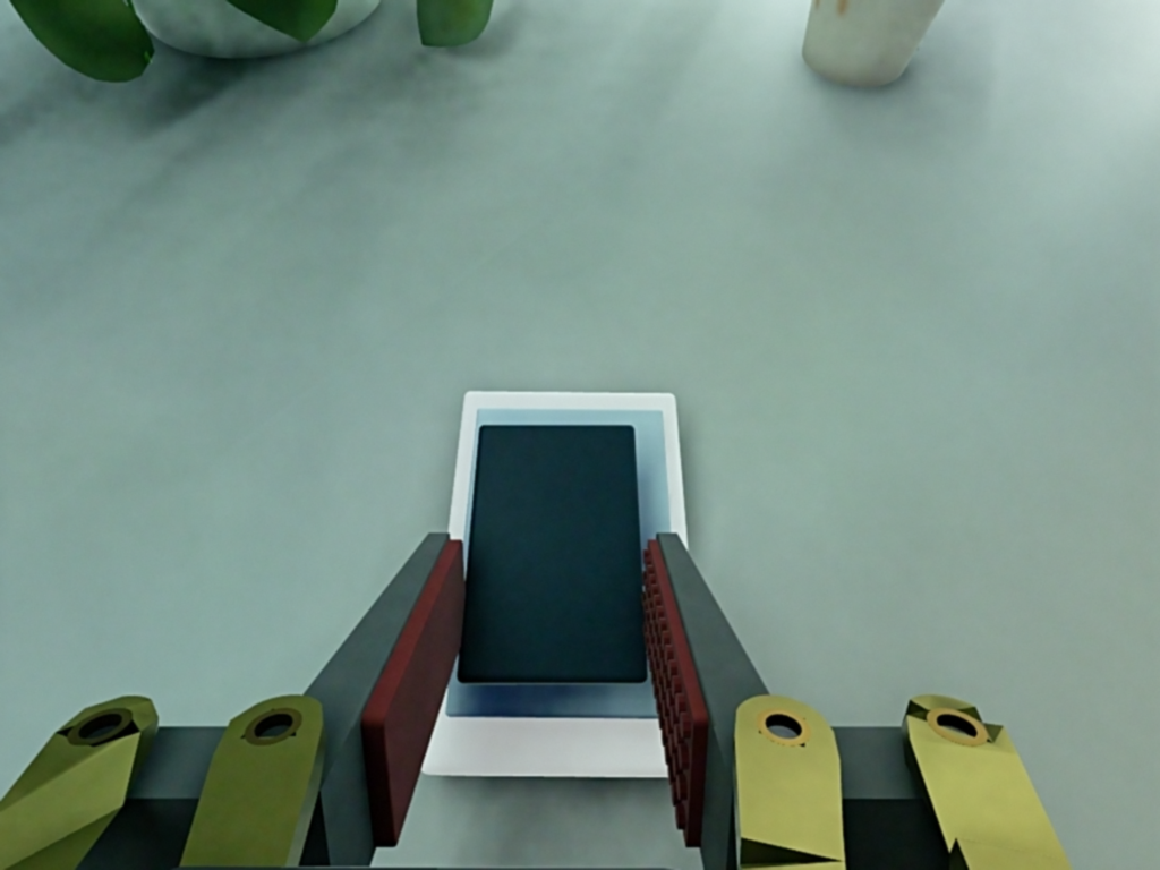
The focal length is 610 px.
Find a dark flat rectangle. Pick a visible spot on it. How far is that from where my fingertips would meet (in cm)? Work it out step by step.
Where the fingertips would meet: pixel (553, 584), depth ≈ 13.5 cm
Dark flat rectangle: pixel (572, 489), depth ≈ 14.8 cm
Forward = object depth - fingertip depth = 14.8 - 13.5 = 1.3 cm
Right of the fingertips ≈ 0.4 cm
Down from the fingertips ≈ -2.0 cm
Straight-line distance = √(forward² + right² + down²) = √(1.3² + 0.4² + (-2.0)²) = 2.4 cm
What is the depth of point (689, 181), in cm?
27.7
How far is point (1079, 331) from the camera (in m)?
0.236
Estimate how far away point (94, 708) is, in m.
0.073
